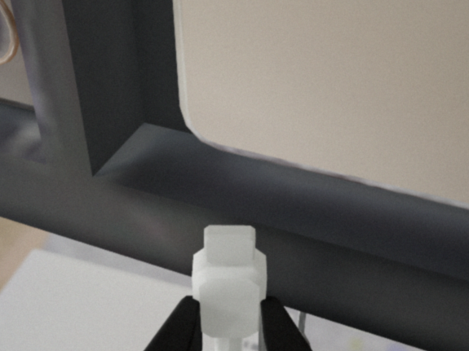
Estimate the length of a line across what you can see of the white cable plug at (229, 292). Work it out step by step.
Physical span ≈ 1.2 cm
Edge pixels: (192, 292), (265, 292)
Apparent span = 265 - 192 = 73 px
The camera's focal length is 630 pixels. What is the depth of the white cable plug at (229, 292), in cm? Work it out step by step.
Distance = focal length × physical span / apparent span = 630 × 1.2 / 73 = 10.4 cm
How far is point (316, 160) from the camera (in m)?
0.117
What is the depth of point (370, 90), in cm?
10.5
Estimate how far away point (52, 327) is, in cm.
36.5
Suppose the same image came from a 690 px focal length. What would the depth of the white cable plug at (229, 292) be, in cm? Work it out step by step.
Distance = focal length × physical span / apparent span = 690 × 1.2 / 73 = 11.3 cm
